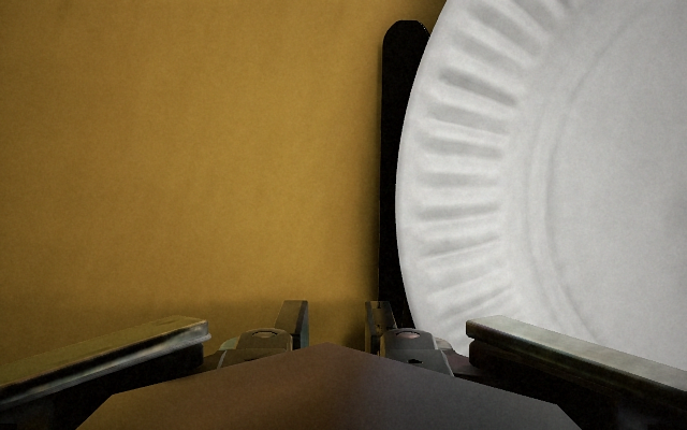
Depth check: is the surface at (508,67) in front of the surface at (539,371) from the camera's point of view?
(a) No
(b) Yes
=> a
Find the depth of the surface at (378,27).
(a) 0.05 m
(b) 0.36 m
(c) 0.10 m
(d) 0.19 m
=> d
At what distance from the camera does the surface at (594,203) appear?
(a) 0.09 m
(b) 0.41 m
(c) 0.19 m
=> c
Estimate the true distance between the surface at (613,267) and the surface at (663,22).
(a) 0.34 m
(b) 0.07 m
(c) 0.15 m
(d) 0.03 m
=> b
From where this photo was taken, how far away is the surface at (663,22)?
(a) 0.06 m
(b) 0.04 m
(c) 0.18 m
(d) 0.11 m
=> c
